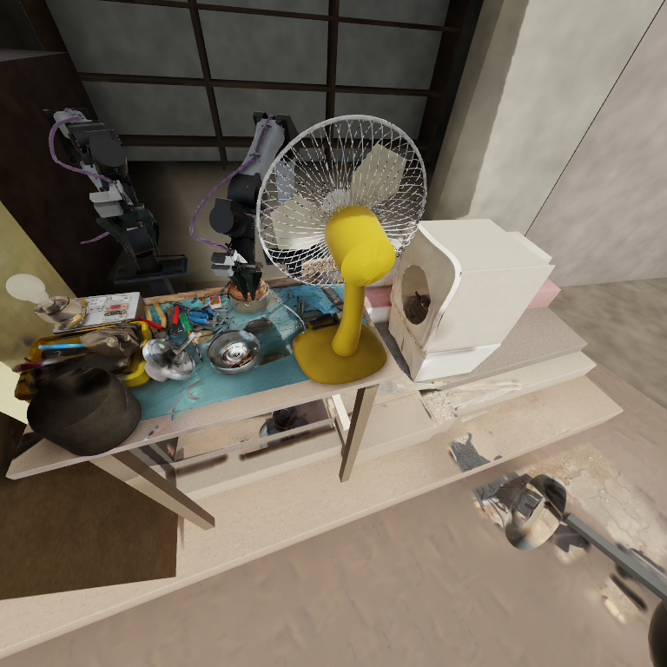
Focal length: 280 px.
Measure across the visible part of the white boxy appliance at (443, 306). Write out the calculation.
Physical span ≈ 90.3 cm
Edges: (406, 361), (499, 226)
Span in the image = √((499 - 406)² + (361 - 226)²) = 164 px
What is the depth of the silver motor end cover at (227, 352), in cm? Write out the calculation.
Physical span ≈ 13.9 cm
Edges: (207, 352), (260, 352)
Span in the image = 260 - 207 = 53 px
Distance from the camera = focal length · physical span / span in the image = 280 · 13.9 / 53 = 73.4 cm
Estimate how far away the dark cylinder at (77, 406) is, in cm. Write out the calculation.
Physical span ≈ 17.6 cm
Edges: (51, 380), (117, 446)
Span in the image = √((117 - 51)² + (446 - 380)²) = 93 px
Distance from the camera = focal length · physical span / span in the image = 280 · 17.6 / 93 = 53.0 cm
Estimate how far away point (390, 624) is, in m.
1.305
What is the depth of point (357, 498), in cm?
148.6
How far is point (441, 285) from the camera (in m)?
1.267
